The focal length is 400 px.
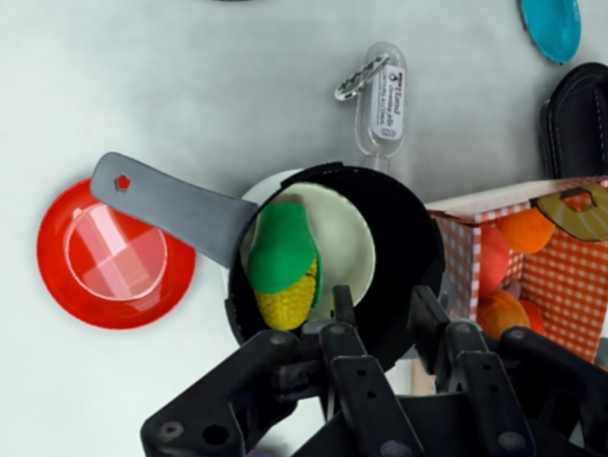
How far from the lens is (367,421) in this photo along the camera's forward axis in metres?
0.075

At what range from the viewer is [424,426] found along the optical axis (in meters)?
0.081

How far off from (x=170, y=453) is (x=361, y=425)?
0.040 m

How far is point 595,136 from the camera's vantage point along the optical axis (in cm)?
35.8

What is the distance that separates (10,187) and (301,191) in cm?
18.0

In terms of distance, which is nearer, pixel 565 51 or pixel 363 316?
pixel 363 316

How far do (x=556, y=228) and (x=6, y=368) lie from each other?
45.8 cm

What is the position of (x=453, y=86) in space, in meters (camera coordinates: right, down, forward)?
(0.116, -0.110, 0.283)

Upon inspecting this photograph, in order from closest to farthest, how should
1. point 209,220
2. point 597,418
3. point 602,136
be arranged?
point 597,418, point 209,220, point 602,136

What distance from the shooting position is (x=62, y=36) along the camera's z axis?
18.8 centimetres

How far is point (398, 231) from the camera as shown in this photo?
239 millimetres

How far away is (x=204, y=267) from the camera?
0.254 meters

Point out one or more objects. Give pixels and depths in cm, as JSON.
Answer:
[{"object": "teal plate", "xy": [555, 30], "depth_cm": 30.3}, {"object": "corn toy", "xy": [292, 275], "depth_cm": 20.9}, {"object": "clear bottle", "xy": [374, 117], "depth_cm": 24.6}]

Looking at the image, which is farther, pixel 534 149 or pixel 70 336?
pixel 534 149

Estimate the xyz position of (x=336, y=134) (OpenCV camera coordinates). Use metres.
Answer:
(0.022, -0.062, 0.262)

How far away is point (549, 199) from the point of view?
0.207 m

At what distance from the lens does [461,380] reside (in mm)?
94

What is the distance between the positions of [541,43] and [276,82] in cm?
25.6
